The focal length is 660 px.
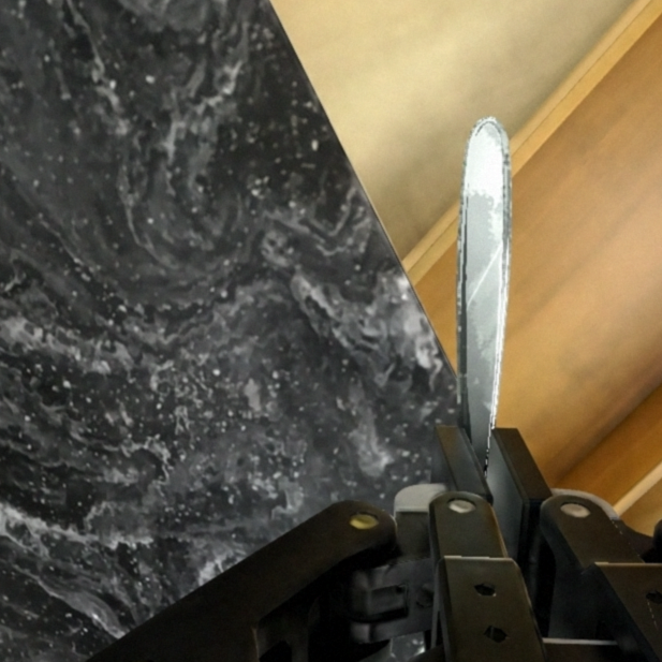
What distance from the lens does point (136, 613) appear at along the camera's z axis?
244 millimetres

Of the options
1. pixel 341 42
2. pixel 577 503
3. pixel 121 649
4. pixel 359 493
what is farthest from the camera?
pixel 341 42

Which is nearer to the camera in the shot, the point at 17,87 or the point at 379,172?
the point at 17,87

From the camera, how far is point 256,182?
20.9 cm

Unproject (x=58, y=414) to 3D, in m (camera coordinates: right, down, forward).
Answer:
(-0.095, 0.029, 0.231)

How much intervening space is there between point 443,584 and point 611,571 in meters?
0.03

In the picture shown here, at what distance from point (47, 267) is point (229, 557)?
11.8 centimetres

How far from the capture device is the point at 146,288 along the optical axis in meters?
0.22

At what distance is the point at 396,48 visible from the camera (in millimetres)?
341

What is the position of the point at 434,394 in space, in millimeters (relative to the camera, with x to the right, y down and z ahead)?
(34, 21, 218)

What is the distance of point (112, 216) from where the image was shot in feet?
0.71

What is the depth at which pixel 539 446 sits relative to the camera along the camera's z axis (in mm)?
367

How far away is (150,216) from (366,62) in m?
0.18

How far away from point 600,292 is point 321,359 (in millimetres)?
196

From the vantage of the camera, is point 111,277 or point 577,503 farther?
point 111,277

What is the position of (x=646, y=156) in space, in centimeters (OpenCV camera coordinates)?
(15.8, -8.8, 33.3)

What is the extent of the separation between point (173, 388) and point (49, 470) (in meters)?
0.06

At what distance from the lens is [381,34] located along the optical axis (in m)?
0.34

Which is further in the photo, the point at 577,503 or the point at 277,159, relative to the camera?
the point at 277,159

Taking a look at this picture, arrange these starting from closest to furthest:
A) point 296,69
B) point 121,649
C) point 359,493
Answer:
point 121,649
point 296,69
point 359,493

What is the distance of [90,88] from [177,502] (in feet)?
0.46

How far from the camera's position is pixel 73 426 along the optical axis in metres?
0.23

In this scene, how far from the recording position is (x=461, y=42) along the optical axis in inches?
13.32
